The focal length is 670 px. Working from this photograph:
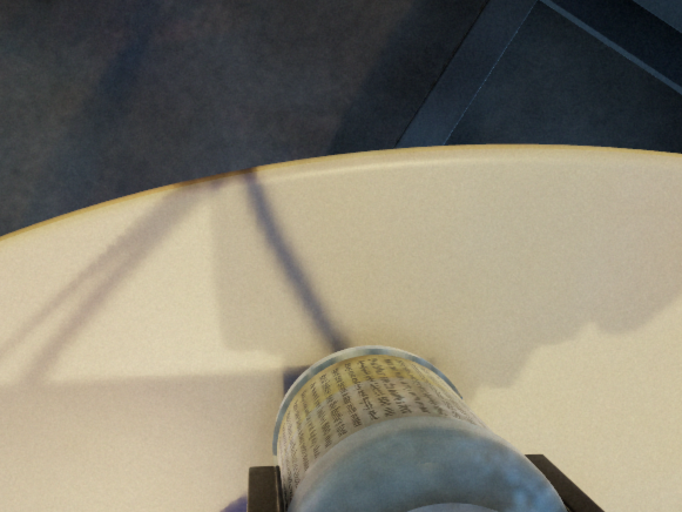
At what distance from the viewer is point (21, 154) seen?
118.1 cm

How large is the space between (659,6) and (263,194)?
114.4 centimetres

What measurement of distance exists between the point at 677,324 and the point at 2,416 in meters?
0.21

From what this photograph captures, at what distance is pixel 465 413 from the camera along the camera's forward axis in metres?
0.15

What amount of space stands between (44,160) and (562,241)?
3.826 feet

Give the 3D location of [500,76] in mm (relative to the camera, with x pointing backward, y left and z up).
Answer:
(-1280, -285, 327)

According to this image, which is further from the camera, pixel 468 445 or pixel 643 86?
pixel 643 86

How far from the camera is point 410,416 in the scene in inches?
5.32

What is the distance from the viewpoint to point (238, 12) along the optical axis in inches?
47.63

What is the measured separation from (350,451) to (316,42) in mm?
1187

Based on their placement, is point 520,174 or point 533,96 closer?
point 520,174

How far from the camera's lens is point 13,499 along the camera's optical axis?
19.8 centimetres

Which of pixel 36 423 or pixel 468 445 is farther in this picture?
pixel 36 423

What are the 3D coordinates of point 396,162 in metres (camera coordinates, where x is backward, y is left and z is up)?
(-0.204, -0.016, 0.028)

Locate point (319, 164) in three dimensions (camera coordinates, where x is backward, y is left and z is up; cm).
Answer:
(-20.2, 0.7, 2.7)

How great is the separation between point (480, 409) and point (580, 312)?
4.2 cm

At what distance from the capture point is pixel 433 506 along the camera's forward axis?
11.3 centimetres

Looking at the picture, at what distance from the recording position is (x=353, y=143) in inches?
49.48

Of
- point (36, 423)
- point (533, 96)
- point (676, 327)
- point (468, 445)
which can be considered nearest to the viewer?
point (468, 445)

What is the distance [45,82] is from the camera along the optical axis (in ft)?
3.86

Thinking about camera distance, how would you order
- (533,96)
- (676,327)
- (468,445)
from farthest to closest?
(533,96), (676,327), (468,445)

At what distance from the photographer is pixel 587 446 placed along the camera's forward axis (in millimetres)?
219
